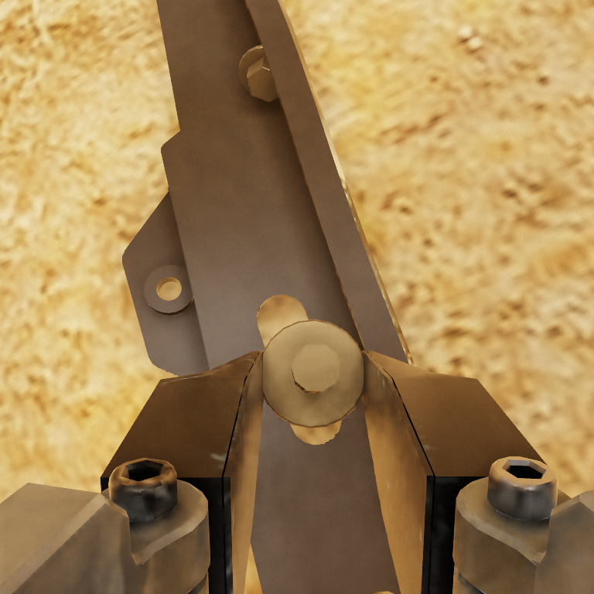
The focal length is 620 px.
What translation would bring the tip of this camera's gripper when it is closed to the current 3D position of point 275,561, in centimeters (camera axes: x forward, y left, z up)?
(5.5, 0.9, -6.1)

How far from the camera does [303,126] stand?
0.622 feet

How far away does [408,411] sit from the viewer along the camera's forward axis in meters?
0.07

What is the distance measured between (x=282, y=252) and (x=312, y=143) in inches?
1.38

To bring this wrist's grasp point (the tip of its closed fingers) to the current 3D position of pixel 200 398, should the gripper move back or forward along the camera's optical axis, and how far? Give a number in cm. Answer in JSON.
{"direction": "back", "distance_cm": 4.2}

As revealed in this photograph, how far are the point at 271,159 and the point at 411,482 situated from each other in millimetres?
158

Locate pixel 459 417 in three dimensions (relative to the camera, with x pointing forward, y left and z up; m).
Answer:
(0.070, -0.018, -0.014)

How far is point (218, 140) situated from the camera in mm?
208

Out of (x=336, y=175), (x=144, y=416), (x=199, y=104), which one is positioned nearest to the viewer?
(x=144, y=416)

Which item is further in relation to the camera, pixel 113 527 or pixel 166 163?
pixel 166 163

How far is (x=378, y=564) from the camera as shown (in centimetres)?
17.4

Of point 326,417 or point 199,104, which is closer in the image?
point 326,417

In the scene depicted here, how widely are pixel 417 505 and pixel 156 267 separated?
0.551 feet

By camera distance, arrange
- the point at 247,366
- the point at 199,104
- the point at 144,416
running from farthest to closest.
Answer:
1. the point at 199,104
2. the point at 247,366
3. the point at 144,416

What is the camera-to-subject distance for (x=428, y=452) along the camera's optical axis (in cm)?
6.2

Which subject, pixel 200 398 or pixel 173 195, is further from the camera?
pixel 173 195

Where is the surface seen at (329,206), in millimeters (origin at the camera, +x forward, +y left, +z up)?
(183, -9, 27)

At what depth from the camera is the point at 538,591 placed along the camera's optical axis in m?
0.04

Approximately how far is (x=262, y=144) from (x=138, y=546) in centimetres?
17.8

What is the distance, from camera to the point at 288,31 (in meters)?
0.20

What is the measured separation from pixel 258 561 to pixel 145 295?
9.2cm

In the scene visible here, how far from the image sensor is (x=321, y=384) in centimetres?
9.2

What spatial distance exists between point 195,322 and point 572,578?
0.587ft

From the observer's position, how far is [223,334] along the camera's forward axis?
0.623ft

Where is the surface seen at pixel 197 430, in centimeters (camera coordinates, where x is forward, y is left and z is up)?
(6.7, 1.1, -1.4)

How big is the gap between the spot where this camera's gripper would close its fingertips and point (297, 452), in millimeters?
71

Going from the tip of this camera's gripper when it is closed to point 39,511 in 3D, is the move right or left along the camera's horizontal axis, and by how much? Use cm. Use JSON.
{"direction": "left", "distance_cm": 1.8}
